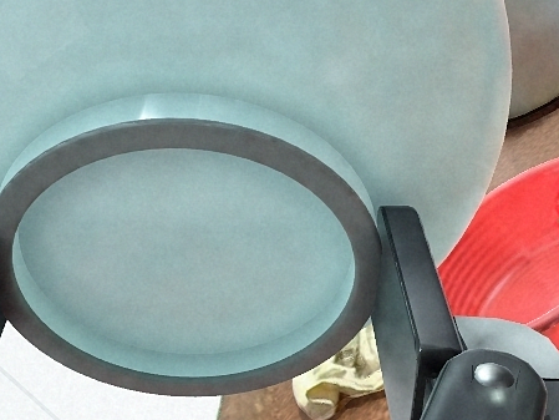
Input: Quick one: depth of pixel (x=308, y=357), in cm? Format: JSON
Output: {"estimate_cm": 14.5}
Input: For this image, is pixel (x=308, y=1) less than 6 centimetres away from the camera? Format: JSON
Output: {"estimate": false}
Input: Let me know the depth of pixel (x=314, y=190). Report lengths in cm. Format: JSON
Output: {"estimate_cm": 11.8}
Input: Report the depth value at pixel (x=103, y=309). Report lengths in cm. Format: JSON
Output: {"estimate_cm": 14.6}
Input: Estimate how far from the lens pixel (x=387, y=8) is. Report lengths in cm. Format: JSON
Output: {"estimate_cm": 12.0}
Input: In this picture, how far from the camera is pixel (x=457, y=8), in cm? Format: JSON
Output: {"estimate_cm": 12.9}
